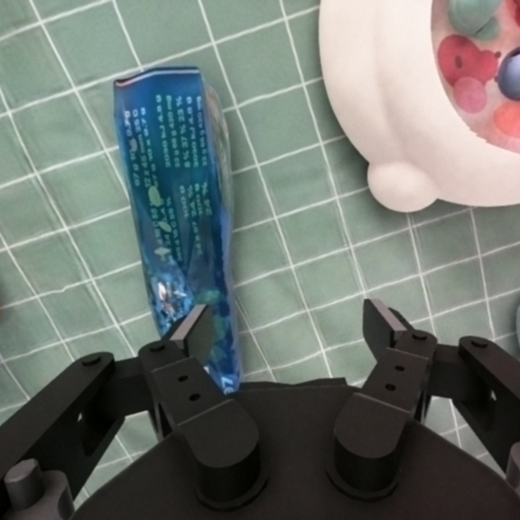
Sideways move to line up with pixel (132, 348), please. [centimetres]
12.1 centimetres left.
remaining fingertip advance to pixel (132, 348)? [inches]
2.7 inches.
